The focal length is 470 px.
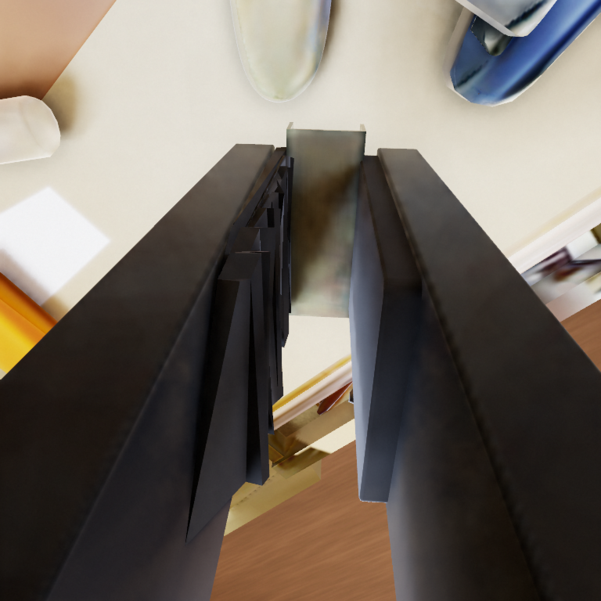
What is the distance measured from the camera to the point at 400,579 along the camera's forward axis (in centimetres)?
4.2

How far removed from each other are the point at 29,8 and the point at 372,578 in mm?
1682

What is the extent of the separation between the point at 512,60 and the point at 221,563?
5.452 feet

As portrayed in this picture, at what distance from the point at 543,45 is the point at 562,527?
0.106m

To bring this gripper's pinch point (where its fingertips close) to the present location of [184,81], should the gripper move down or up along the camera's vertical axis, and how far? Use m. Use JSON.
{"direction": "up", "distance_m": 0.039}

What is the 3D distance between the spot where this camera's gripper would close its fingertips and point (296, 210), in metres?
0.008

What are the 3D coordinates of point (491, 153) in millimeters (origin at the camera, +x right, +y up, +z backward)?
(47, 36, -116)

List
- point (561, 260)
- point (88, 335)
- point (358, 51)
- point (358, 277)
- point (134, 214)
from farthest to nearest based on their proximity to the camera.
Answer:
point (561, 260) > point (134, 214) > point (358, 51) > point (358, 277) > point (88, 335)

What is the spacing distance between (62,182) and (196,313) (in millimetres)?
112

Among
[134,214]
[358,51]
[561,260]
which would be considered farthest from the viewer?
[561,260]

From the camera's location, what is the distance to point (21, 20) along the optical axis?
0.107 meters

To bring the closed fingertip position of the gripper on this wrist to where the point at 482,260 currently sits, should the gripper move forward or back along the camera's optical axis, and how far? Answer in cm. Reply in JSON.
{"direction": "back", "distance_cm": 4.4}

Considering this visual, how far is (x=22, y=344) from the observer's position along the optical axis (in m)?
0.142

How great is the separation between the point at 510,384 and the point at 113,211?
0.124 metres

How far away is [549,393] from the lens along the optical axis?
0.083ft

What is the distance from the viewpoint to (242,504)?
80.7cm

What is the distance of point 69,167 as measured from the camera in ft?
0.406

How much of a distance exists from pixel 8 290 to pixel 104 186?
45 mm

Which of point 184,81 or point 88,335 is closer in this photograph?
point 88,335

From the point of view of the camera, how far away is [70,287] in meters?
0.142

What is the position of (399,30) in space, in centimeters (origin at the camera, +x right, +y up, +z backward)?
(2.2, 5.9, -10.4)

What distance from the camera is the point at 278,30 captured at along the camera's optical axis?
97 millimetres

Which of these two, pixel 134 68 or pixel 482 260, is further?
pixel 134 68

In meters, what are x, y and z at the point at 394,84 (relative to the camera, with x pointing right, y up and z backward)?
(0.022, 0.050, -0.109)

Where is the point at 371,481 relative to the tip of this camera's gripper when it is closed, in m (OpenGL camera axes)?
(0.003, -0.031, 0.035)

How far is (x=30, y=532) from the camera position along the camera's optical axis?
0.018 metres
